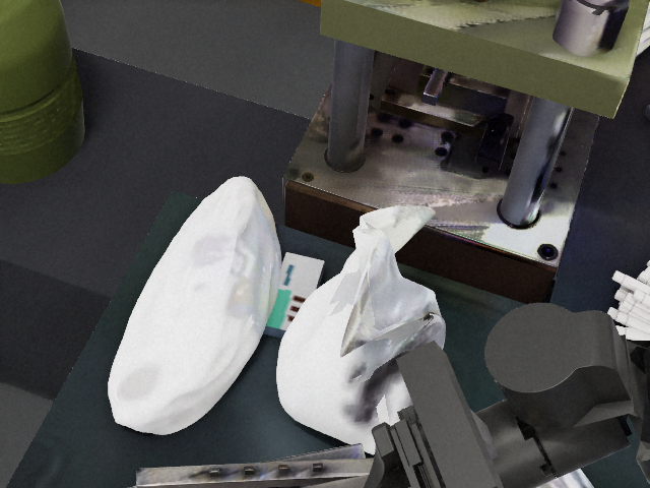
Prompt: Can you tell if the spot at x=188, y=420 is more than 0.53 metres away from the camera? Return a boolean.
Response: True

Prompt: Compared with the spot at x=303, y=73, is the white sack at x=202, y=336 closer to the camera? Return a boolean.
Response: True

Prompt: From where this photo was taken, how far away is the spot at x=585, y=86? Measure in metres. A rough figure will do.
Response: 0.8

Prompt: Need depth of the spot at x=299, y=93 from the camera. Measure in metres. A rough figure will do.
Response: 2.4

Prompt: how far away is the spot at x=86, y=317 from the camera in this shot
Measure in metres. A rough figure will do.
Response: 1.5

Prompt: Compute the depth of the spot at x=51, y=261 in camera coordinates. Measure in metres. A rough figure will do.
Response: 1.4

